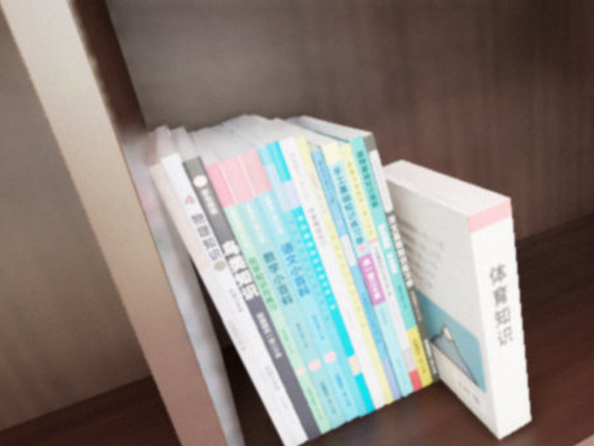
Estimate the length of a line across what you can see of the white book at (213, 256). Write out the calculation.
Physical size: about 27.0 cm
Opposite edges: (156, 127), (298, 444)
Size in the image = sqrt((298 - 156)^2 + (444 - 127)^2) = 347 px
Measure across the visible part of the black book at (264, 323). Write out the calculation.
Physical size: about 26.7 cm
Opposite edges: (176, 128), (316, 436)
Size in the image = sqrt((316 - 176)^2 + (436 - 128)^2) = 338 px
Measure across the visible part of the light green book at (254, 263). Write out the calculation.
Physical size: about 25.7 cm
Opposite edges: (197, 135), (329, 430)
Size in the image = sqrt((329 - 197)^2 + (430 - 135)^2) = 323 px
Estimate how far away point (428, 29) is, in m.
0.489
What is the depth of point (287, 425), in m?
0.357
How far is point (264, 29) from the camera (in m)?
0.425
